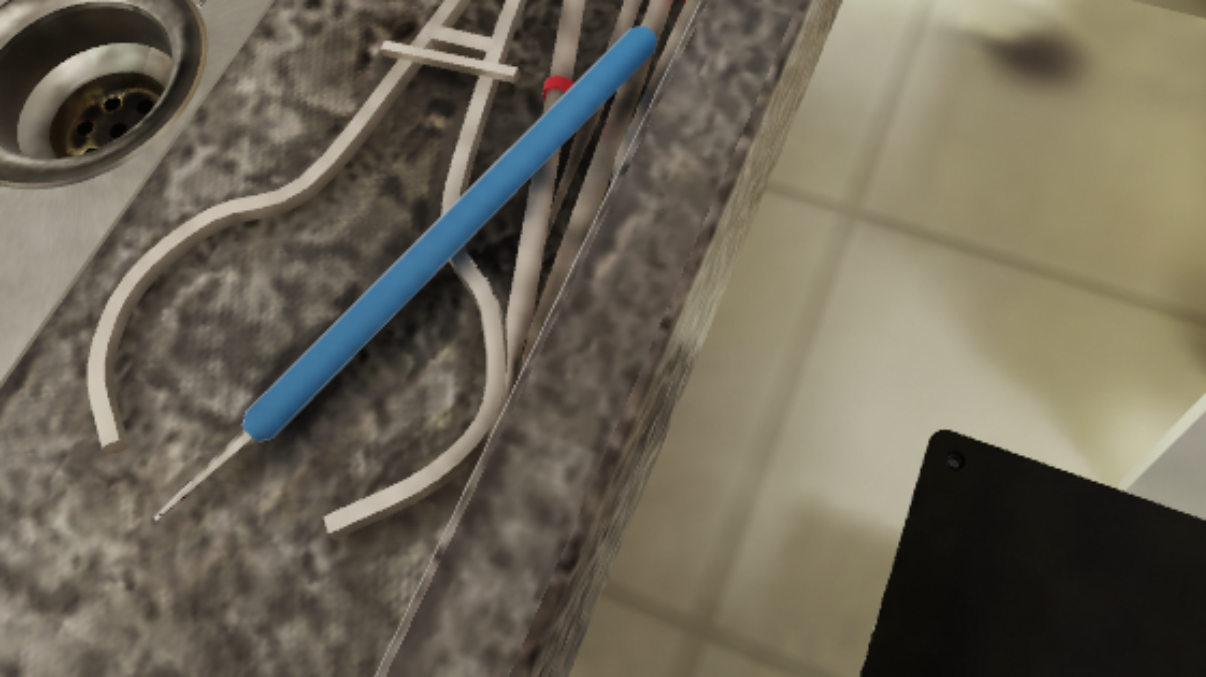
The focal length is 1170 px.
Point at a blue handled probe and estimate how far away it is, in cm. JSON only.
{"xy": [291, 396], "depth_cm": 20.8}
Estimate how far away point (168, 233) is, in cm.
23.7
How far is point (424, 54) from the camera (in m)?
0.25
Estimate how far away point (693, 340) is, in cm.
22.1
